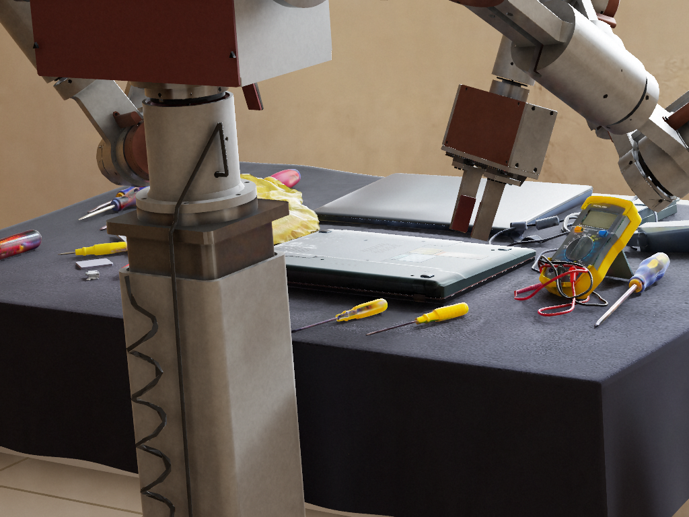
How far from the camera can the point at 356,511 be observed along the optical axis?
268.4cm

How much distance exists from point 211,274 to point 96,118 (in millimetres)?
391

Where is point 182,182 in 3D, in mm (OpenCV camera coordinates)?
(-177, -83, 2502)

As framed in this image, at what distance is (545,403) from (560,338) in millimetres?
139

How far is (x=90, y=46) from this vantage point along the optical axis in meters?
2.479

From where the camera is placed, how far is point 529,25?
89.72 inches

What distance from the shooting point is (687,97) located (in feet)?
8.182

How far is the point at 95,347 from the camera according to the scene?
2878 mm

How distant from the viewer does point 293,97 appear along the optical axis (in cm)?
412.0

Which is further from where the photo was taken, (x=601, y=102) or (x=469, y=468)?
(x=469, y=468)

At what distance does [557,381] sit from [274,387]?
1.068ft

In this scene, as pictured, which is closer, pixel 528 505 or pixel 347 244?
pixel 528 505

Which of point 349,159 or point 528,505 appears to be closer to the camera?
point 528,505

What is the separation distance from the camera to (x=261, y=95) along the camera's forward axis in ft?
13.652

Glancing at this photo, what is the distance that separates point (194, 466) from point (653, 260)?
64.8 cm

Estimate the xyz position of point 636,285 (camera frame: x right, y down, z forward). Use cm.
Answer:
(35.2, 3.2, 277.2)

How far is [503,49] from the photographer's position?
269.4 centimetres
